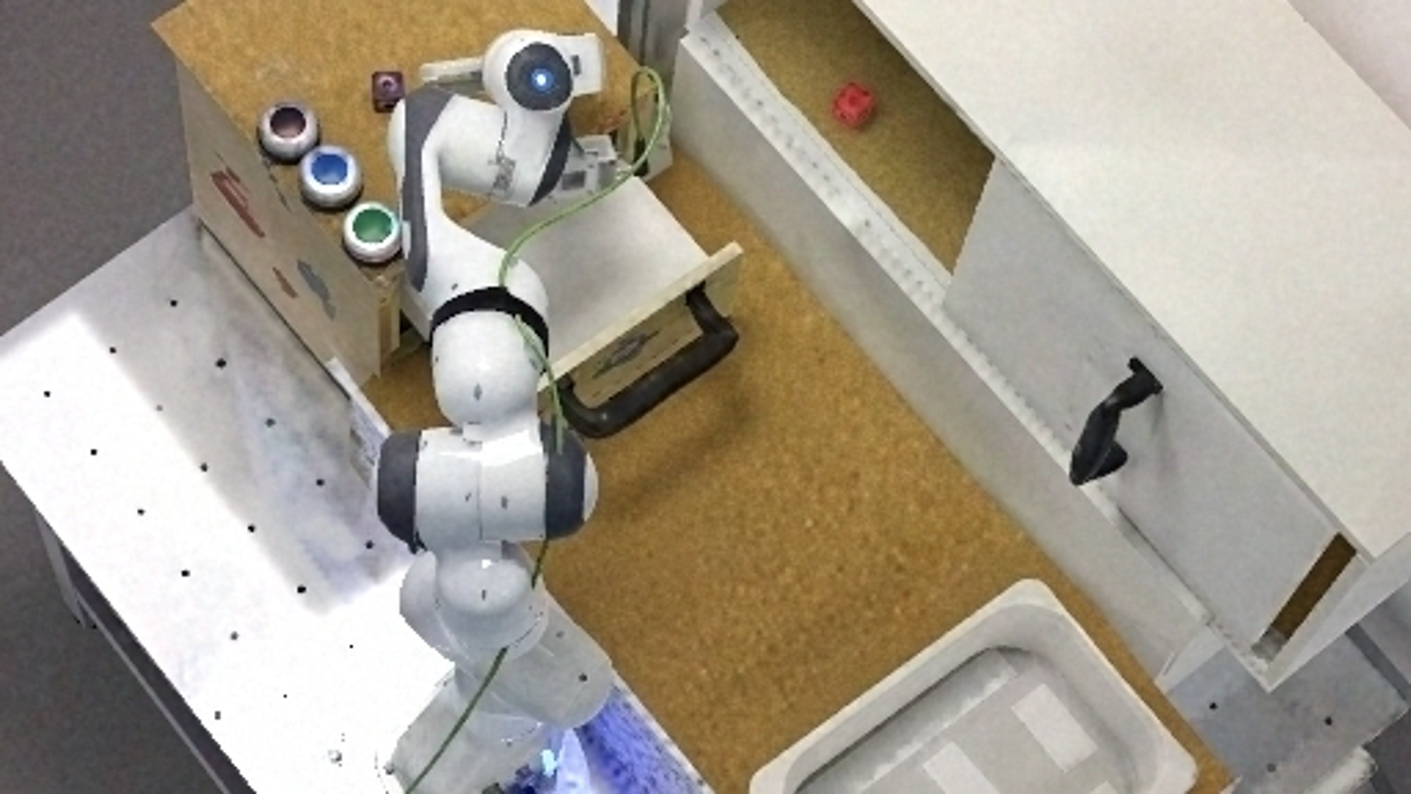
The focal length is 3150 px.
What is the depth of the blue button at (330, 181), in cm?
346.1
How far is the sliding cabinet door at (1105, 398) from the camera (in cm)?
328.8
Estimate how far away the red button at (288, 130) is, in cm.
344.5
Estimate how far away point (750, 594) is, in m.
3.58
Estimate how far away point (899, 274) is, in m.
3.48
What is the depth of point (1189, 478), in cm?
321.3
